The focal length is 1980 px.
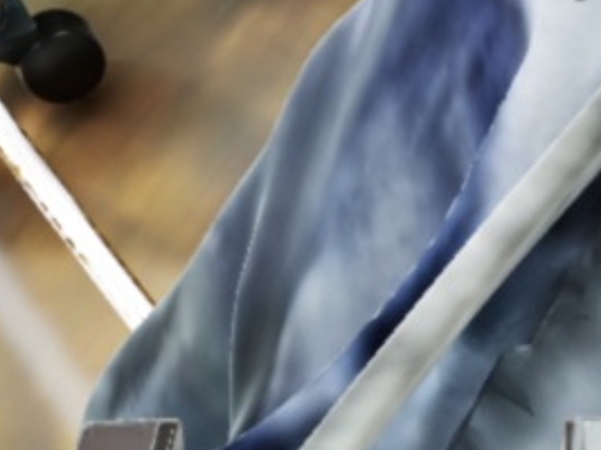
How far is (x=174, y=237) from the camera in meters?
1.159

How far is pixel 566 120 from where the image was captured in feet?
0.874

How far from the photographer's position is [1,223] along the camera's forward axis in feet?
3.794

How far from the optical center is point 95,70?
1.174m

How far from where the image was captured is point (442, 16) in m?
0.323

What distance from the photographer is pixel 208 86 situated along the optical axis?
3.998ft

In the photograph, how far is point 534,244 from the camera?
0.830ft

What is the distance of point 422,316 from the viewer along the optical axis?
0.229 m

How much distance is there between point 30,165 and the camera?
1.039 metres
